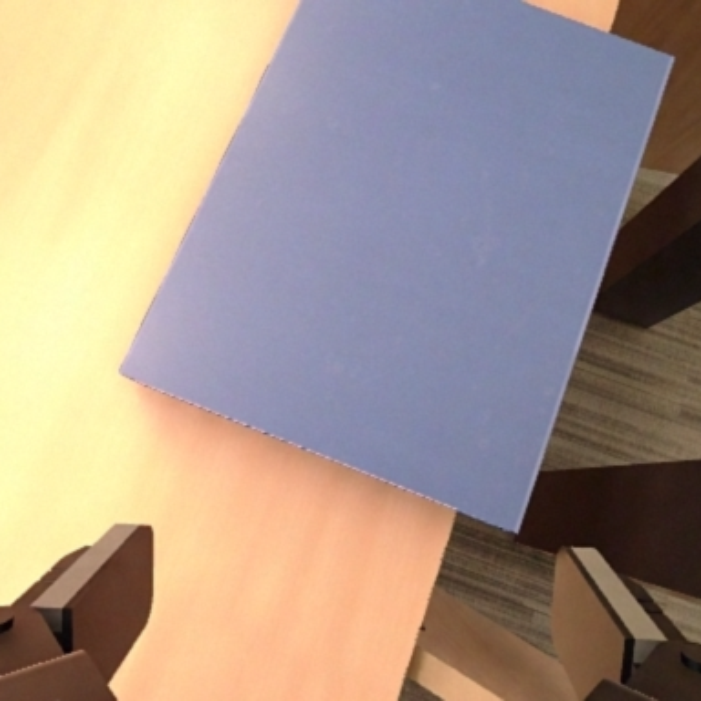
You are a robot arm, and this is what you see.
How much more must the gripper move forward for its fingers to be level with the blue folder @ (510, 163)? Roughly is fine. Answer: 0.27 m
Describe the move, relative to the hand, that would put the fingertips at the surface at (334, 55). Roughly is fine. Answer: left by 0.02 m, up by 0.20 m and forward by 0.29 m
For this image, determine the depth of the surface at (229, 537). Roughly is fine. Answer: 0.38 m
left/right + up/down from the tool axis to the blue folder @ (510, 163)
Roughly is fine. Answer: right by 0.09 m and up by 0.13 m
The surface at (486, 333) is the target. How far do I shift sideways and vertically to align? Roughly is fine. Answer: right by 0.07 m and up by 0.03 m
